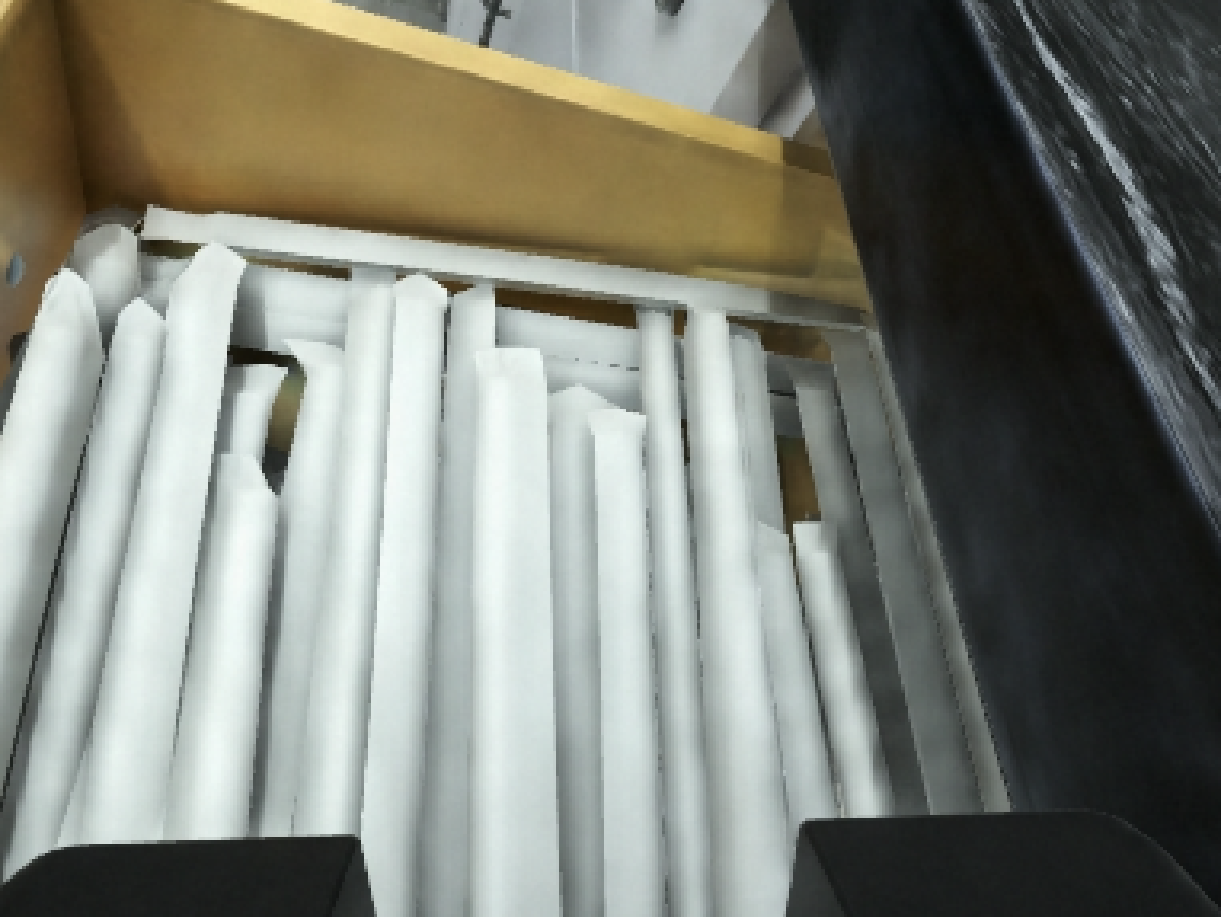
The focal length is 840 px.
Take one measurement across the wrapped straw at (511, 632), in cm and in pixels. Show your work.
Actual size ≈ 1.8 cm
Edges: (469, 632), (552, 632)
Apparent size = 552 - 469 = 83 px
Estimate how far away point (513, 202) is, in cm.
24.5
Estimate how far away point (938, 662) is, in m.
0.201
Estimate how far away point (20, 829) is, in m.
0.143
